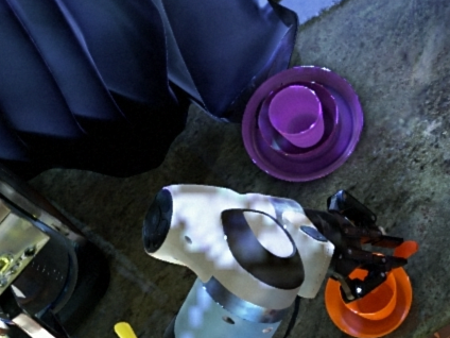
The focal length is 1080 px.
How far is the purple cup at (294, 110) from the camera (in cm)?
169.0
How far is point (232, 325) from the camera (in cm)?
106.1
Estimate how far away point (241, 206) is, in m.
1.13
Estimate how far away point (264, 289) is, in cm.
104.3
